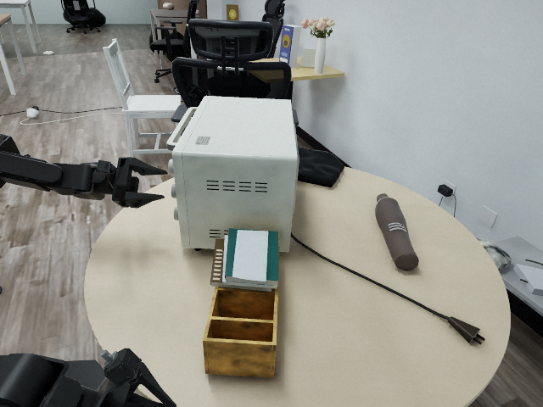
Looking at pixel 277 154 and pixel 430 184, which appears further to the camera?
pixel 430 184

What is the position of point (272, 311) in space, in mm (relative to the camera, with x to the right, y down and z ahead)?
(2, 210, 724)

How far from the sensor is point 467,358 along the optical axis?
27.54 inches

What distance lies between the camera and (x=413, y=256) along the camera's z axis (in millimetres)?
872

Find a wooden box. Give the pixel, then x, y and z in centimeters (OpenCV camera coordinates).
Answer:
[243,352], at (-4.5, 24.5, 61.3)

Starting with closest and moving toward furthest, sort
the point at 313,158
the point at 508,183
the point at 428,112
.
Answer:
the point at 313,158 → the point at 508,183 → the point at 428,112

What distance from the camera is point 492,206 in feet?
5.948

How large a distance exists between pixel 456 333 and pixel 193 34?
4.847 ft

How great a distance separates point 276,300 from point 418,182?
1822 mm

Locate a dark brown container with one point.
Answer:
[394, 228]

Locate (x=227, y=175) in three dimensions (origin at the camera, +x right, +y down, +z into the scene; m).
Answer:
(-0.093, -0.060, 0.793)

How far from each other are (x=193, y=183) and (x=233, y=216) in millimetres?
118

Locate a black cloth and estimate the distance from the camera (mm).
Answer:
(321, 170), 1275 mm

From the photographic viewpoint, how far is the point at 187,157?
772mm

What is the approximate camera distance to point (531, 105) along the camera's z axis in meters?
1.564

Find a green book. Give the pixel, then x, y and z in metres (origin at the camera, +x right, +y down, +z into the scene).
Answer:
[273, 281], at (0.004, 0.142, 0.679)

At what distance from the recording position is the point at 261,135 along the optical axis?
86.7 cm

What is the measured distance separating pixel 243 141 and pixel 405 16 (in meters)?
1.793

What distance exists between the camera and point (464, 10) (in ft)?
5.833

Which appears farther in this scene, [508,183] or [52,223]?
[52,223]

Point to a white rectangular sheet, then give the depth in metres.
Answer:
(250, 248), 0.748 metres

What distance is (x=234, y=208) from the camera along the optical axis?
0.836 metres
